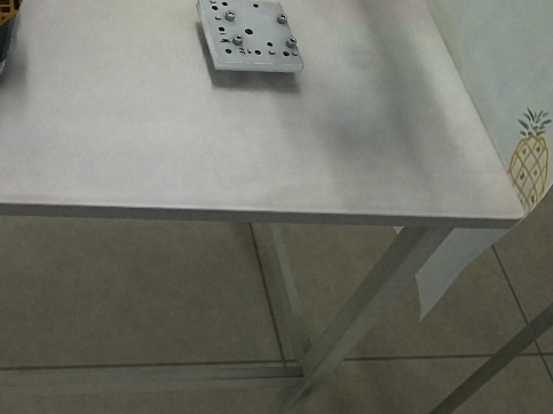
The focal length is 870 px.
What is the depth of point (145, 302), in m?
1.748
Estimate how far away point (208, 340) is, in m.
1.724
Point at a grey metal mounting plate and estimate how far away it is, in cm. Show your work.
Pixel: (249, 32)
Endpoints: (205, 33), (292, 36)
Span in the image = √((292 - 205)² + (36 - 33)²) = 87 px
Physical span ≈ 11.5 cm
Distance from the camera = focal length × physical span / span in the image = 870 × 11.5 / 87 = 115.0 cm
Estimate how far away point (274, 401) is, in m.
1.629
